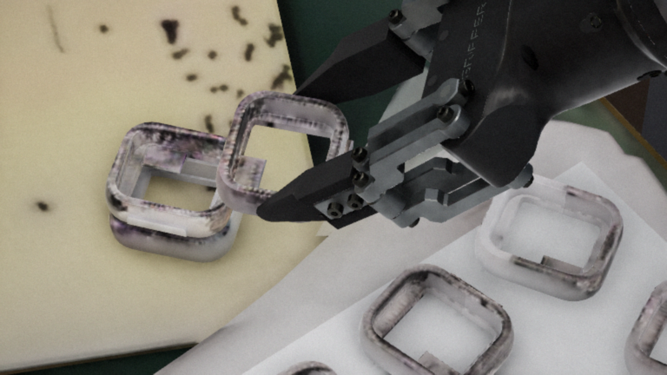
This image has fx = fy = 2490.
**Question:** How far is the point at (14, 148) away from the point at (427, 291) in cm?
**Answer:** 19.1 cm

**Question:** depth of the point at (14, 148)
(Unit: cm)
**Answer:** 99.4 cm

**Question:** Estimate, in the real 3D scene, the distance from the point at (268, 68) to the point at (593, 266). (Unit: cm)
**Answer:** 18.5 cm

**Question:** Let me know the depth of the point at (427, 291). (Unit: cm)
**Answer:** 90.7 cm

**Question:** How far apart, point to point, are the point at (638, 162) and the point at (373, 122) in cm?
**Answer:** 11.5 cm

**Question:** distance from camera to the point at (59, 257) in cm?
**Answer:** 96.2 cm

